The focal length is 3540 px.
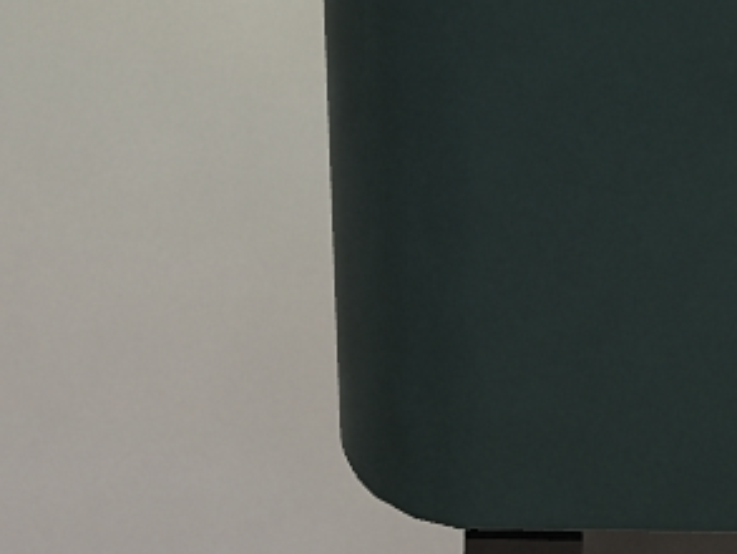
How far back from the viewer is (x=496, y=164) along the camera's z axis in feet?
0.63

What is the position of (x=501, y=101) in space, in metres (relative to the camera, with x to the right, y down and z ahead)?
(0.007, -0.009, 0.190)

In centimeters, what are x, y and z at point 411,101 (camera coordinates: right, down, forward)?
(0.2, -0.9, 19.1)

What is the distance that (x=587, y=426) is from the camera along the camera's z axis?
20.3cm

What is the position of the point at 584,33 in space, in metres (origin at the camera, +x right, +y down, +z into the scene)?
(0.011, -0.013, 0.187)

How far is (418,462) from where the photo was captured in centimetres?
20.6

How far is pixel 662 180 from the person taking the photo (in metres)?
0.19

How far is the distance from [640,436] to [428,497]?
0.043 ft

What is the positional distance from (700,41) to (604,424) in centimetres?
2.6

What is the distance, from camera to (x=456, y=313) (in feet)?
0.65

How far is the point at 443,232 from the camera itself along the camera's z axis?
19.5cm

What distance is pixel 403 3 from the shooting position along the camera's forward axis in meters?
0.19

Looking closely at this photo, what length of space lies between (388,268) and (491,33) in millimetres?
18

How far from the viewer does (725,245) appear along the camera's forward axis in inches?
7.67

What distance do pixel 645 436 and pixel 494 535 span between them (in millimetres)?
12

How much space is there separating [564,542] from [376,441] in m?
0.01

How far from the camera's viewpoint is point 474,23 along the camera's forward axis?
0.613 feet
